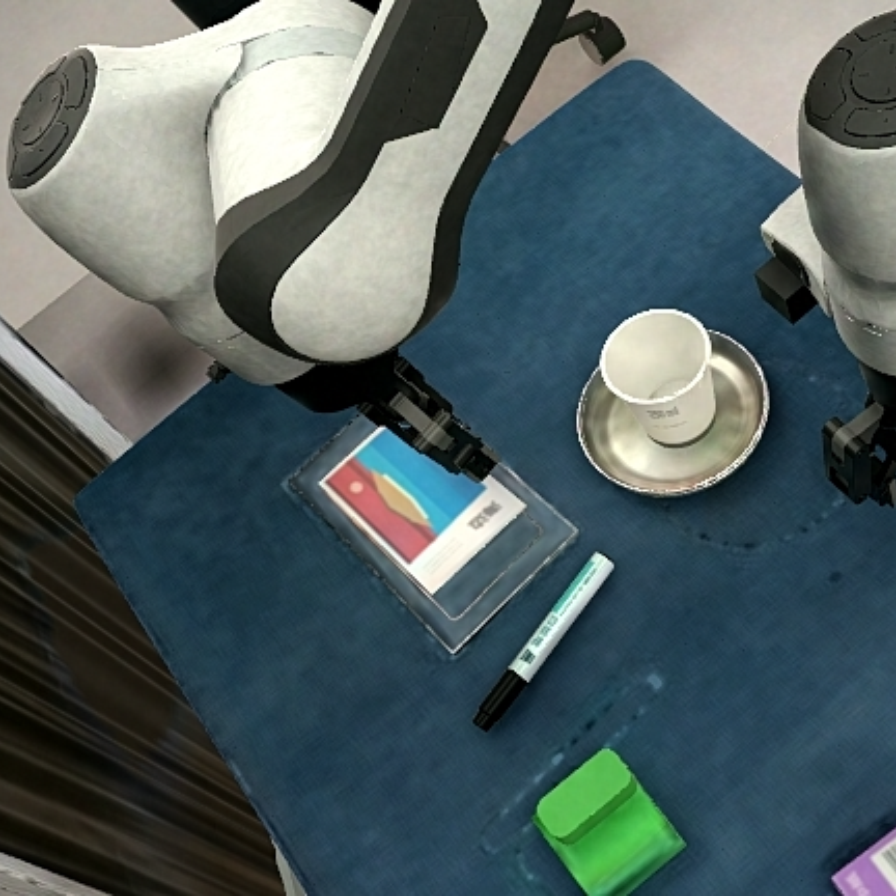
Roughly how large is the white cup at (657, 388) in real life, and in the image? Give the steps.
Physical size ≈ 9.6 cm
Endpoints: (652, 309), (662, 445)
Size in the image = √((662 - 652)² + (445 - 309)²) = 136 px
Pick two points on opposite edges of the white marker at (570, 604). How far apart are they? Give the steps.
Physical size ≈ 9.8 cm
Endpoints: (519, 673), (607, 556)
Size in the image = √((607 - 519)² + (673 - 556)²) = 146 px
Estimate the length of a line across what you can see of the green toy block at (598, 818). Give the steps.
Physical size ≈ 7.9 cm
Endpoints: (567, 778), (644, 879)
Size in the image = √((644 - 567)² + (879 - 778)²) = 127 px
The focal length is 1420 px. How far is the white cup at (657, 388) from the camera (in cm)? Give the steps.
Depth = focal length · physical size / size in the image = 1420 · 9.6 / 136 = 100.2 cm
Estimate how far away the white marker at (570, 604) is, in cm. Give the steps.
Depth = focal length · physical size / size in the image = 1420 · 9.8 / 146 = 95.3 cm
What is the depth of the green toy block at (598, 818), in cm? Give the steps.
Depth = focal length · physical size / size in the image = 1420 · 7.9 / 127 = 88.3 cm
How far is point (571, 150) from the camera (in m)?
1.171
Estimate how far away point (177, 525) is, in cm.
110.1
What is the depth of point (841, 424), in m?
0.758
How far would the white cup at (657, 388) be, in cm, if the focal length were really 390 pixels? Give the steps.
Depth = focal length · physical size / size in the image = 390 · 9.6 / 136 = 27.5 cm
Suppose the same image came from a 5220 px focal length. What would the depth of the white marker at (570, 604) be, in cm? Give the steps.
Depth = focal length · physical size / size in the image = 5220 · 9.8 / 146 = 350.4 cm
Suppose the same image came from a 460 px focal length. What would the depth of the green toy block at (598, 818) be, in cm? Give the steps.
Depth = focal length · physical size / size in the image = 460 · 7.9 / 127 = 28.6 cm
